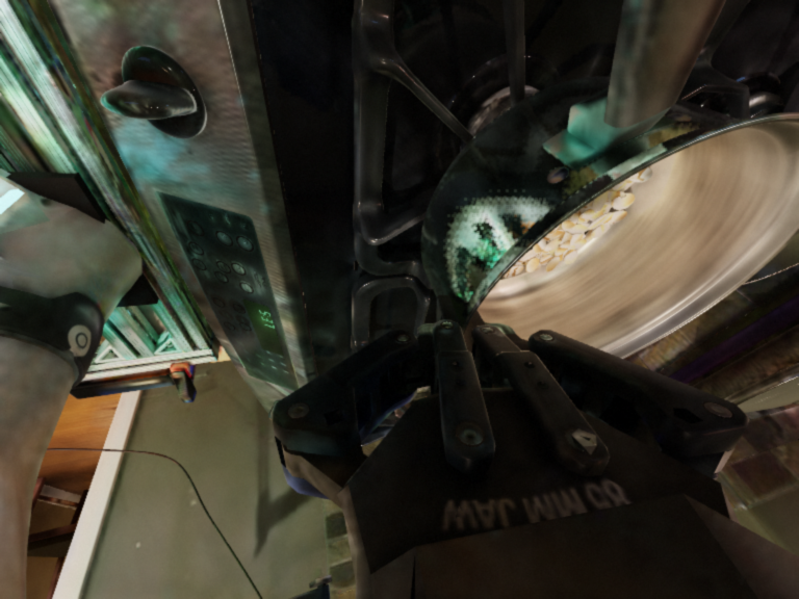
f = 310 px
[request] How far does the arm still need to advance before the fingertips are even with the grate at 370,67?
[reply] About 0.026 meters.
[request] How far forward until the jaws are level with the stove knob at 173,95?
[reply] That'd be 0.054 meters.
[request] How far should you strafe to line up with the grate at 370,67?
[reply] Roughly 0.042 meters to the left for the grate at 370,67.
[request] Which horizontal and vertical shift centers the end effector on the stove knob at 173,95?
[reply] 0.156 meters to the left and 0.108 meters up should do it.
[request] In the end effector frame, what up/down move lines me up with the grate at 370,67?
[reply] Approximately 0.115 meters up.
